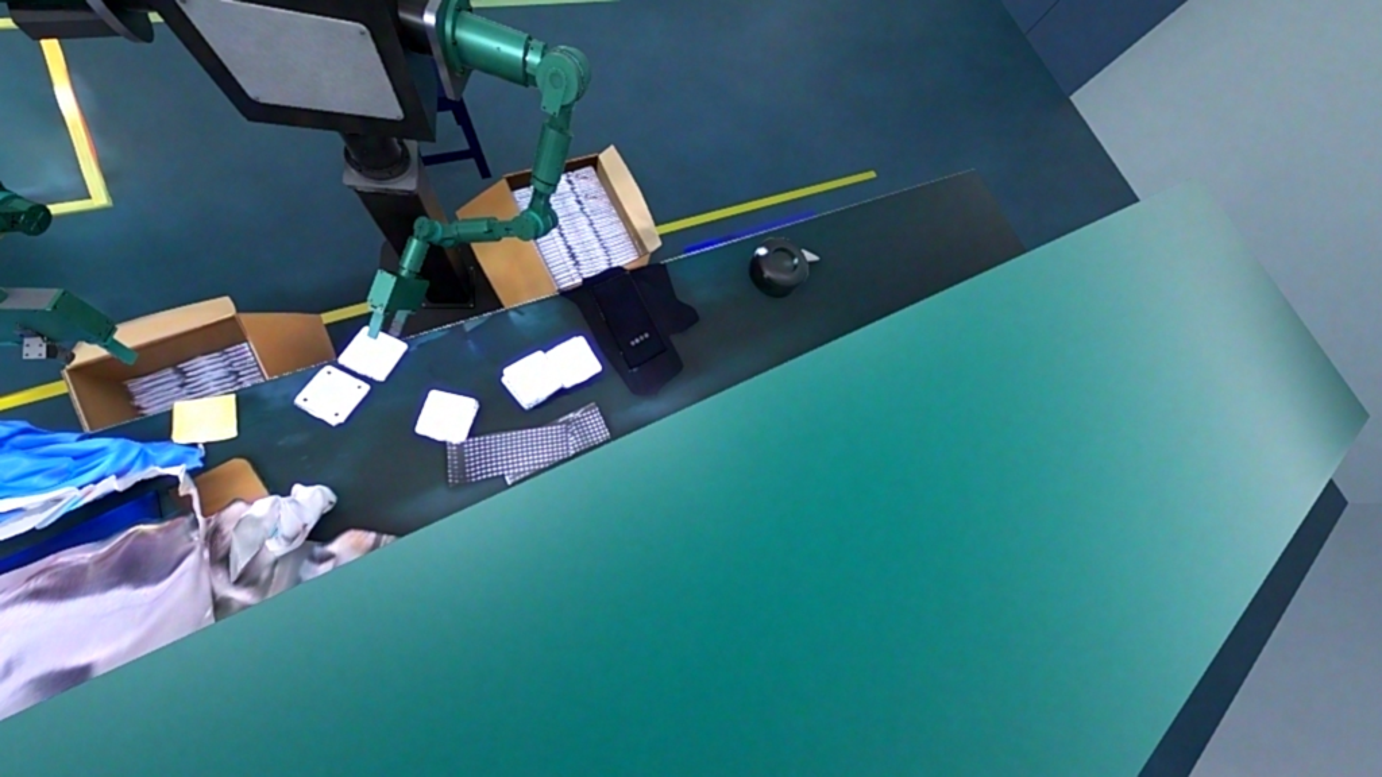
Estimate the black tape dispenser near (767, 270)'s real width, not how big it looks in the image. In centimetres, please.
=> 22
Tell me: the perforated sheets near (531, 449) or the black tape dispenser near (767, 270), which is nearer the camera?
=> perforated sheets
